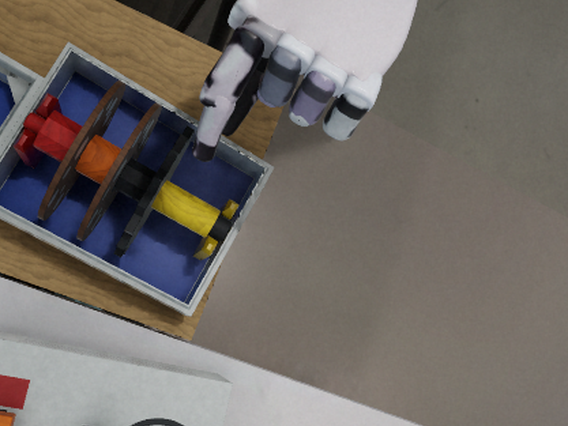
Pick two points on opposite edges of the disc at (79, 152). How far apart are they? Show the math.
Real size ≈ 10.7 cm
Edge pixels: (40, 219), (122, 81)
Size in pixels = √((122 − 40)² + (219 − 81)²) = 161 px
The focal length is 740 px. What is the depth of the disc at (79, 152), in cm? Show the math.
Depth = focal length × real size ÷ size in pixels = 740 × 10.7 ÷ 161 = 49.2 cm
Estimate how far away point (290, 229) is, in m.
1.409
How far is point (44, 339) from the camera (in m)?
0.572
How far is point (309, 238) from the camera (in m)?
1.421
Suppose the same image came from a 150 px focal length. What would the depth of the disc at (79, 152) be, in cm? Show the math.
Depth = focal length × real size ÷ size in pixels = 150 × 10.7 ÷ 161 = 10.0 cm
